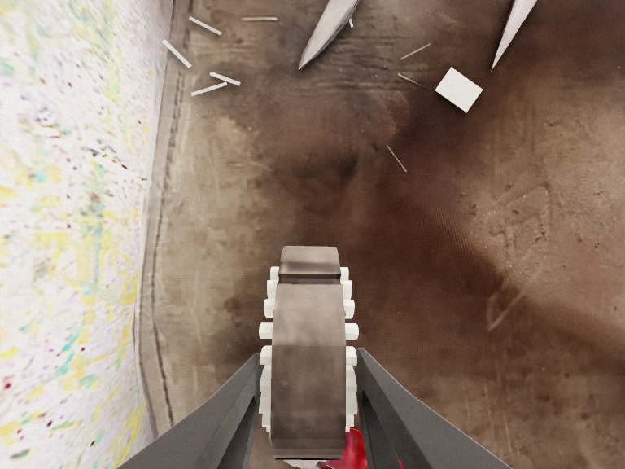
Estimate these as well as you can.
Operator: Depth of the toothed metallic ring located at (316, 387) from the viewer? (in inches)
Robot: 3.4 inches.
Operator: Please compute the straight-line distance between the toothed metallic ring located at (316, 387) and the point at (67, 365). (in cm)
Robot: 14.4 centimetres.
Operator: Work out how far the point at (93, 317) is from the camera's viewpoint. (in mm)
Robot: 149 millimetres.
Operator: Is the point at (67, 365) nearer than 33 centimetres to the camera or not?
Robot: Yes.
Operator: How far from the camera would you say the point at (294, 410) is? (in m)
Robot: 0.087 metres.
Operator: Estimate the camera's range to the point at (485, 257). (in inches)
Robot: 7.6 inches.
